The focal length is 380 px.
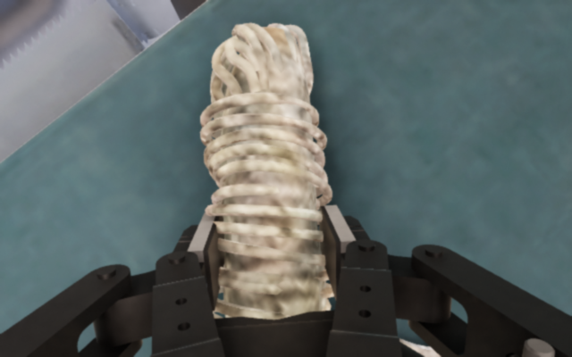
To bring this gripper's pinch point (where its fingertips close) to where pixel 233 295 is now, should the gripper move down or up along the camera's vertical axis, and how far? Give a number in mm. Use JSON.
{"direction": "down", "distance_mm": 21}

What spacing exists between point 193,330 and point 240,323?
0.01 meters

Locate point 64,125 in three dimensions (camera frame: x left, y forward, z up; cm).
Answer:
(10.7, 18.3, 2.6)

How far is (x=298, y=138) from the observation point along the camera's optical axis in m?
0.14

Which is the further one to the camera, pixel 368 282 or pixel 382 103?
pixel 382 103

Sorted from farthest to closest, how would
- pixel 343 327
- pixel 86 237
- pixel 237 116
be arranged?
pixel 86 237 > pixel 237 116 > pixel 343 327

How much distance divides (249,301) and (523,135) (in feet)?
0.51

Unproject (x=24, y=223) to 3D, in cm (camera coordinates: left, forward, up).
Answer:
(12.3, 17.9, -2.1)

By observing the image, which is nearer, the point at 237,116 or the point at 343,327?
the point at 343,327

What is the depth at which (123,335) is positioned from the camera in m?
0.10

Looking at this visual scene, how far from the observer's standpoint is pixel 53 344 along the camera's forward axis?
0.08 meters

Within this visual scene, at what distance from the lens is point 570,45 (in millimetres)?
194

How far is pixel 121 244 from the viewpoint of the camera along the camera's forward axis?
0.591 ft

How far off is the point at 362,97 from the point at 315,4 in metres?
0.05

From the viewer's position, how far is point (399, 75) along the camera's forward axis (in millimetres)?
190

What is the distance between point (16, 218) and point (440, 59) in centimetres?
21.9

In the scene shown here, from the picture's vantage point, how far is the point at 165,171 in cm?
18.3

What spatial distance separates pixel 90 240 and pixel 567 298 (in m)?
0.23

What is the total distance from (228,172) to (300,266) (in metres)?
0.04

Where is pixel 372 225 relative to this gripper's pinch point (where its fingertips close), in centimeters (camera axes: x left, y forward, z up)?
(-4.7, 3.0, 0.1)

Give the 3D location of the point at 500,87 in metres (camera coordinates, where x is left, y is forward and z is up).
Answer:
(-0.108, 0.191, 0.045)

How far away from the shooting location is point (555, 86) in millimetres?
192

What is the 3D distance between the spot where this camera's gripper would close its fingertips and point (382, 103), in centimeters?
8.8

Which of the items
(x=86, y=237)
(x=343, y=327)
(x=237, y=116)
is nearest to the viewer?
(x=343, y=327)

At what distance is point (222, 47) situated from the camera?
0.477ft

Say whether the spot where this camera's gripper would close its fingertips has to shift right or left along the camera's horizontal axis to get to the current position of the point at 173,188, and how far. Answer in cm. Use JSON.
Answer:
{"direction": "left", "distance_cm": 4.8}

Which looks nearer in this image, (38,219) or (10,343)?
(10,343)
